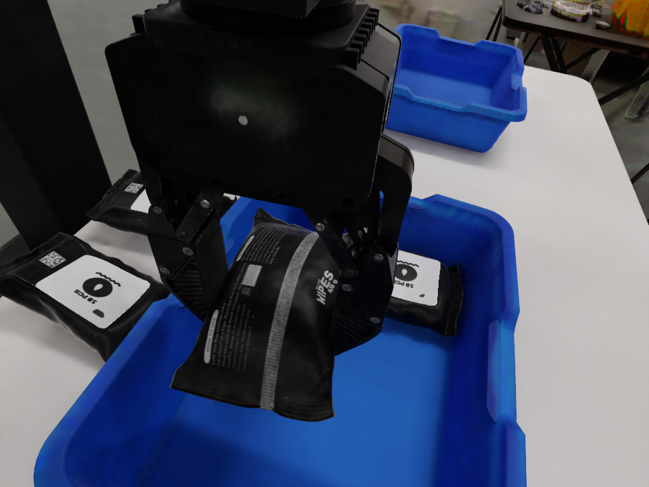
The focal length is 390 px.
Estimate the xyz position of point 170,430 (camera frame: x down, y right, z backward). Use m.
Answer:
(0.131, -0.108, -0.272)

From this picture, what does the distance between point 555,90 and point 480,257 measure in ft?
2.122

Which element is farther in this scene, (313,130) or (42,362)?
(42,362)

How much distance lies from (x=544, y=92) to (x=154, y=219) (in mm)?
864

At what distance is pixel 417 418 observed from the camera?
0.969 feet

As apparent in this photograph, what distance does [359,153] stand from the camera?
11.0cm

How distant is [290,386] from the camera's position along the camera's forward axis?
19.5 centimetres

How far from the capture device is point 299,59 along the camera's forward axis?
0.314 feet

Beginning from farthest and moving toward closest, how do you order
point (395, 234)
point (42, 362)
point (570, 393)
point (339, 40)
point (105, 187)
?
point (105, 187), point (570, 393), point (42, 362), point (395, 234), point (339, 40)

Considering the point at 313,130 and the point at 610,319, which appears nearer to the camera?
the point at 313,130

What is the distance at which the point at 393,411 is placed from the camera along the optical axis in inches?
11.70

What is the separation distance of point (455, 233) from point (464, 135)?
260mm

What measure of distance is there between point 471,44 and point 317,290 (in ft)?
2.394

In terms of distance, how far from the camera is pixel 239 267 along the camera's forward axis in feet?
0.723

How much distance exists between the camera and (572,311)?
38.9 centimetres

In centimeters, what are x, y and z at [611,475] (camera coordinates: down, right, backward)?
(16.9, 20.9, -28.2)

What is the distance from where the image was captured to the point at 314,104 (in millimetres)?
103

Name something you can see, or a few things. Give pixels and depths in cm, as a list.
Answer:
- black packet (284,280): 21.4 cm
- empty blue bin (468,85): 77.3 cm
